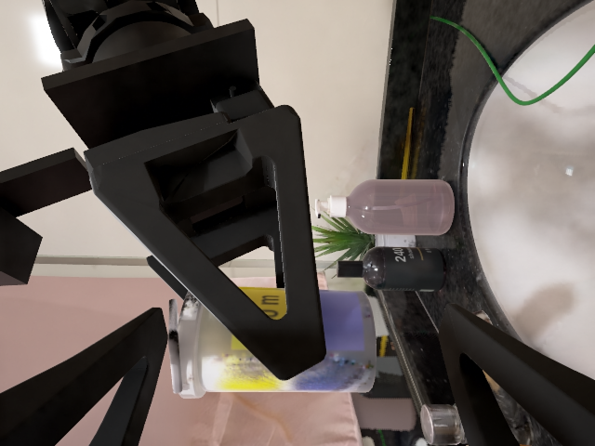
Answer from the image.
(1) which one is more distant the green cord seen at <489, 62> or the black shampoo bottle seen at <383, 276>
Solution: The more distant is the black shampoo bottle.
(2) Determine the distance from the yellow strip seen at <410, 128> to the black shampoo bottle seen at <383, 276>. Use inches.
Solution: Somewhere around 10.9 in.
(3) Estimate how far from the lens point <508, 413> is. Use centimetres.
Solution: I'd say 28.4 cm.
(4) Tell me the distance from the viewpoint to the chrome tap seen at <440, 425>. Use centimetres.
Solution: 29.5 cm or so.
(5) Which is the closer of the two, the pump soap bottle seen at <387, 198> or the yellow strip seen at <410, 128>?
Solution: The pump soap bottle is closer to the camera.
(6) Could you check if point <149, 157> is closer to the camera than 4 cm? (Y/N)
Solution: N
